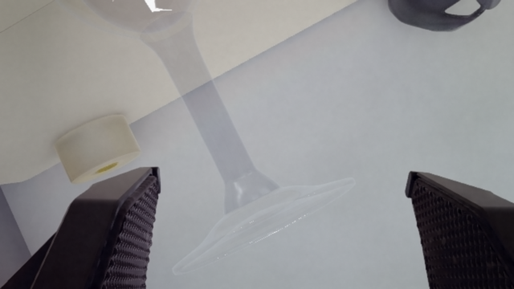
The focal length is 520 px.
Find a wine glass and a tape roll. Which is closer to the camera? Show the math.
Wine glass: at (167, 22), depth ≈ 17.7 cm
Tape roll: at (95, 146), depth ≈ 62.4 cm
Depths: 17.7 < 62.4
Closer to the camera: wine glass
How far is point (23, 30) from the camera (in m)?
0.34
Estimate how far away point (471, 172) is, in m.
0.68
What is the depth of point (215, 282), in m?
0.74
